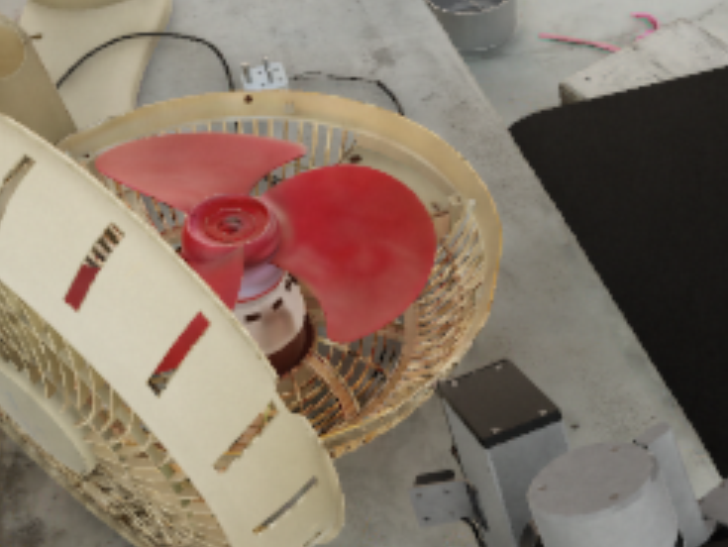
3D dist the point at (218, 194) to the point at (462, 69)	44.0cm
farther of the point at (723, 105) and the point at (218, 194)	the point at (723, 105)
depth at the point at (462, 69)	136.6cm
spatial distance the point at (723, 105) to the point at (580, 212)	21.2cm
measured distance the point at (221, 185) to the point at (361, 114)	15.2cm
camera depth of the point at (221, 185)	104.3cm
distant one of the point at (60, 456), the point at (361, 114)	the point at (361, 114)
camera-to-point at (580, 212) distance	129.9cm
